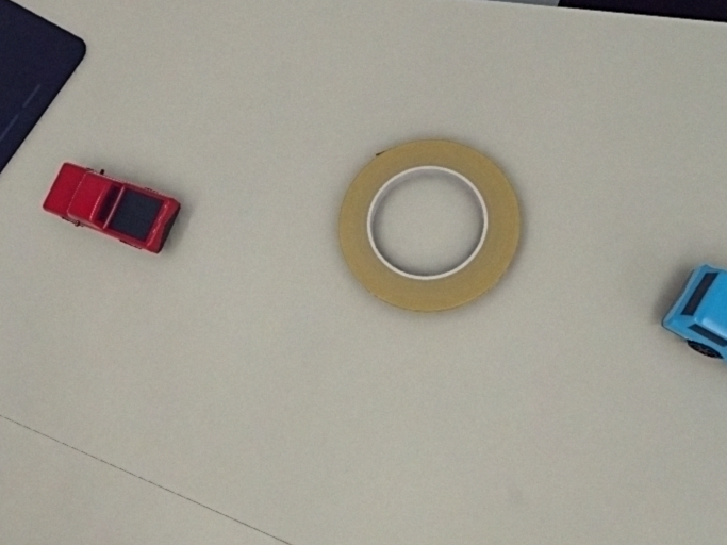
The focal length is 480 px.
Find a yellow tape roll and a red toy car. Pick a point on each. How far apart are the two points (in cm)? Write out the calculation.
Yellow tape roll: at (361, 262), depth ≈ 31.5 cm
Red toy car: at (121, 215), depth ≈ 35.2 cm
Offset in the image plane ≈ 17.8 cm
Depth offset = 35.2 − 31.5 = 3.7 cm
Total distance = √(offset in the image plane² + depth offset²) = √(17.8² + 3.7²) = 18.2 cm
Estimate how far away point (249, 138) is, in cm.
36.9
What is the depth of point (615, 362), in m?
0.280
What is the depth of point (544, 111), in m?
0.323
